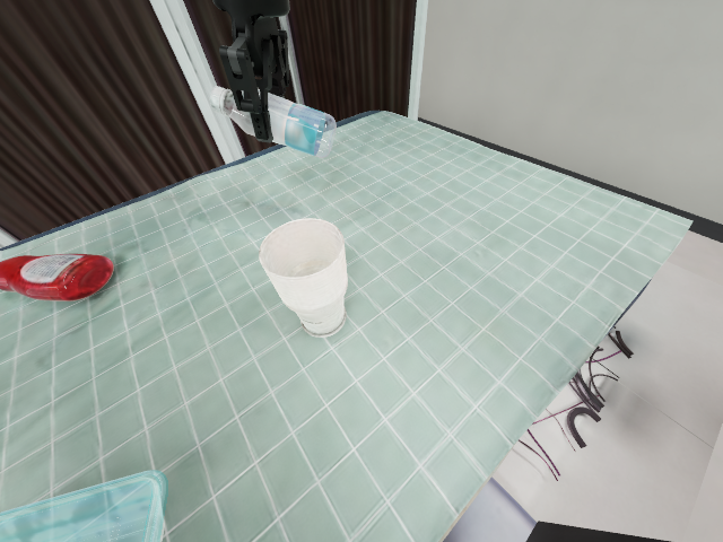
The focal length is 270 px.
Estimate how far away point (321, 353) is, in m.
0.312
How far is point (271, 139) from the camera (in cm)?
34.7
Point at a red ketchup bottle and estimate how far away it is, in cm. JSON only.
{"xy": [50, 273], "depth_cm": 35.5}
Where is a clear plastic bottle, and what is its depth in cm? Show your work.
Position in the image: (304, 138)
Opposite edges: (270, 117), (334, 139)
Apparent size = √((334 − 270)² + (139 − 117)²) = 68 px
Real size ≈ 8.8 cm
Depth = focal length × real size ÷ apparent size = 270 × 8.8 ÷ 68 = 34.9 cm
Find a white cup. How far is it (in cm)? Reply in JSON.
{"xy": [305, 286], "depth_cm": 23.0}
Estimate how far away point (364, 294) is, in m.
0.364
